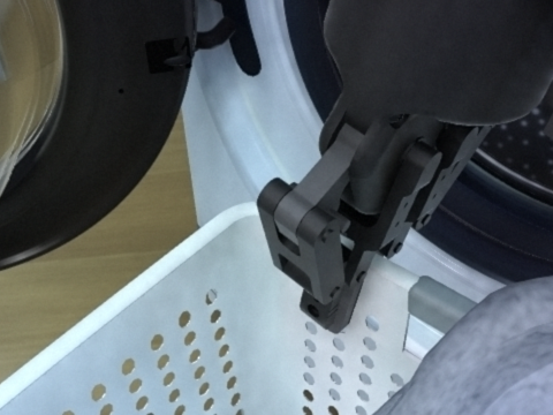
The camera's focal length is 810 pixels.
**Compare the depth of the surface at (282, 63) and the surface at (138, 307); which is closer to the camera?**
The surface at (138, 307)

**From where this photo was taken, how far away is the surface at (285, 117)?**
61.7 centimeters

**The surface at (143, 232) is how far from the camera?**
100.7 centimeters

**the surface at (462, 232) vs the surface at (515, 117), which is further away**
The surface at (462, 232)

**the depth at the surface at (234, 156)?**
65.8 centimeters

**how far away is the surface at (234, 156) from the surface at (462, 232)**
19.5 centimeters

